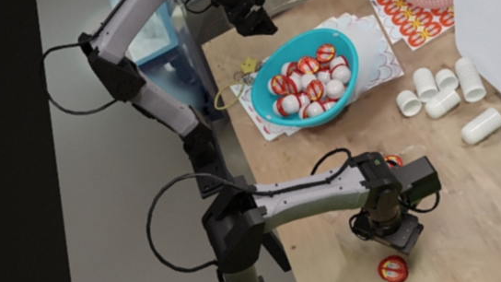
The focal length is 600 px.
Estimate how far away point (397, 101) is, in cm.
136.8
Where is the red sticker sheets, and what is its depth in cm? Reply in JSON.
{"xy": [401, 22], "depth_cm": 150.7}
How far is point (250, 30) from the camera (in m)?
1.17
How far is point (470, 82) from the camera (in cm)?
131.1
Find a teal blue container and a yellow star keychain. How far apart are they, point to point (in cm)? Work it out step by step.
Teal blue container: at (297, 44), depth ≈ 148.6 cm
Yellow star keychain: at (245, 65), depth ≈ 159.1 cm
Difference across the image ≈ 13.6 cm
Depth difference = 159.1 - 148.6 = 10.5 cm
Total distance = √(difference across the image² + depth difference²) = √(13.6² + 10.5²) = 17.2 cm
